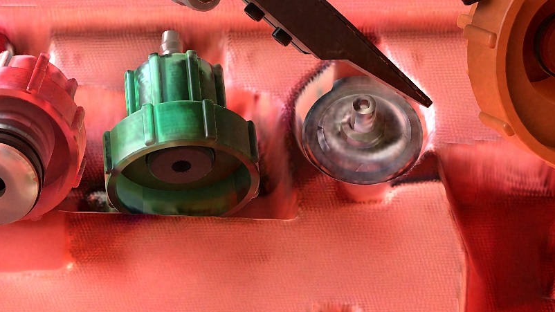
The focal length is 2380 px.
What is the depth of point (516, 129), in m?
0.606
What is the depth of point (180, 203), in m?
0.835
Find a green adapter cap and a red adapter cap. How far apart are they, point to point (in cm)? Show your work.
Green adapter cap: at (214, 147), depth: about 79.5 cm
Red adapter cap: at (36, 167), depth: about 77.9 cm
Difference in the image plane: about 5.8 cm
Depth difference = 79.5 - 77.9 = 1.6 cm
Distance = sqrt(difference in the image plane^2 + depth difference^2) = sqrt(5.8^2 + 1.6^2) = 6.0 cm
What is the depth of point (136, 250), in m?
0.810
